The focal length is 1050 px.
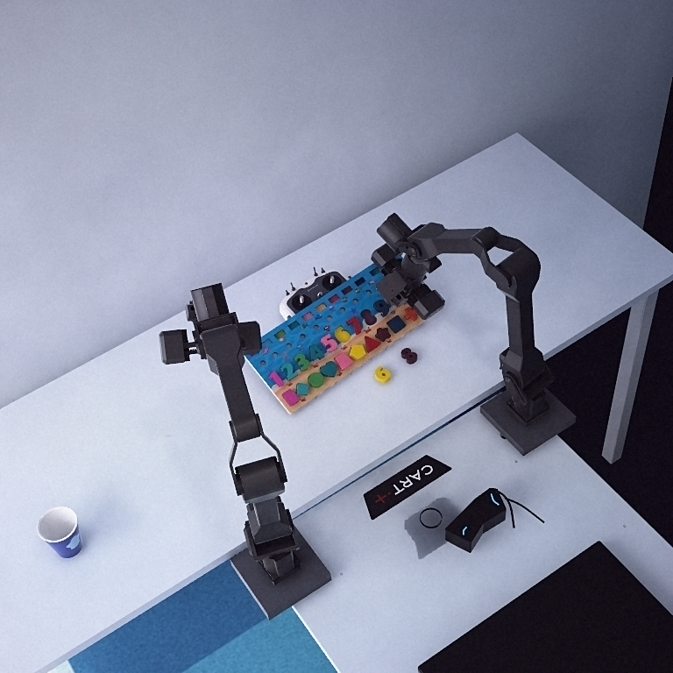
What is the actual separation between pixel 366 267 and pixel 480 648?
0.887 m

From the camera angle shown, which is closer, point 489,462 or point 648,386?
point 489,462

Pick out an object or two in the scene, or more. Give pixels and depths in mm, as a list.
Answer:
- puzzle board (335, 302): 2324 mm
- paper cup (66, 534): 2055 mm

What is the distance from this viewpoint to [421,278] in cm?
221.9

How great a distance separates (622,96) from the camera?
9.866 feet

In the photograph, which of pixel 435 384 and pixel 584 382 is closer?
pixel 435 384

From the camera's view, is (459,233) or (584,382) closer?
(459,233)

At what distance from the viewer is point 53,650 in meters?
1.908

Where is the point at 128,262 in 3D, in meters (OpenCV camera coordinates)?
(-0.453, -0.161, 2.296)

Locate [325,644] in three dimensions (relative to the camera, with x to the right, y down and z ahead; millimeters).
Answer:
(-20, 562, 1923)

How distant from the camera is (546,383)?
2114 mm

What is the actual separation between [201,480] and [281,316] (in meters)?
0.457

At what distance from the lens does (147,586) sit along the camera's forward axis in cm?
197.7

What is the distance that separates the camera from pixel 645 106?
3.107 metres

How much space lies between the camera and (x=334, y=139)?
2.433 meters

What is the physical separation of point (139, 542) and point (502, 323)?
0.909m

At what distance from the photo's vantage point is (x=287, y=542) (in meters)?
1.919

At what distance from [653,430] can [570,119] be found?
923 mm
